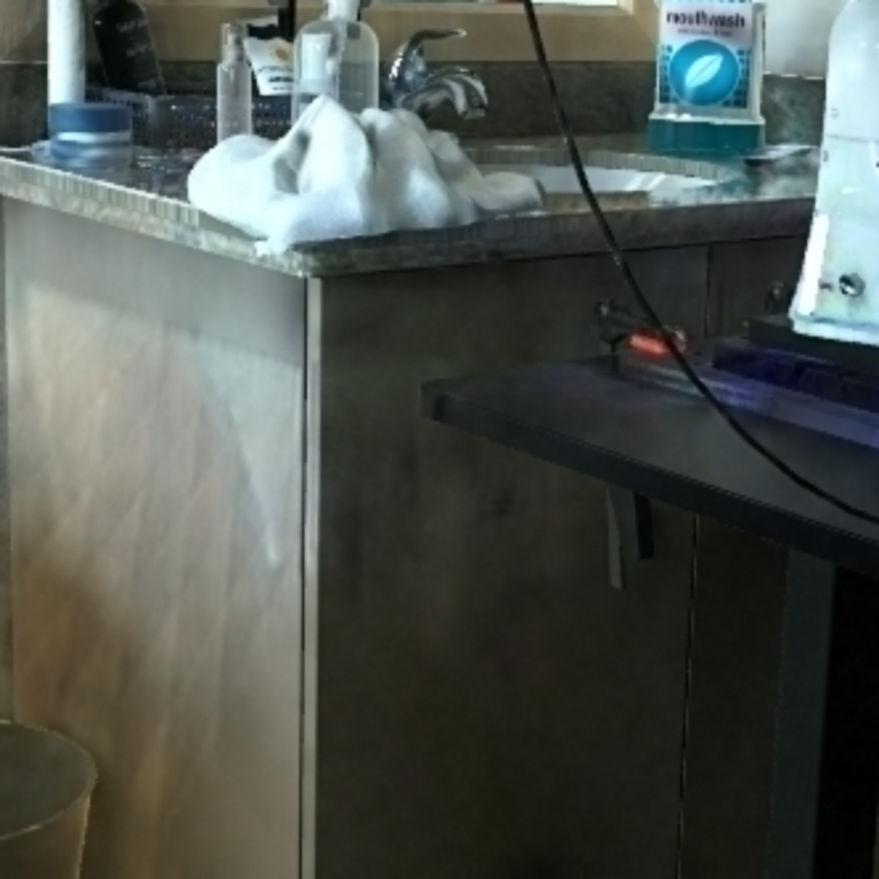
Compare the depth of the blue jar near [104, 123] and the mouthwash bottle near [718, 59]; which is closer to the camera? blue jar
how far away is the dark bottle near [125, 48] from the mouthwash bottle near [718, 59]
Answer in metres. 0.60
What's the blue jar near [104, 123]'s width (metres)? 0.07
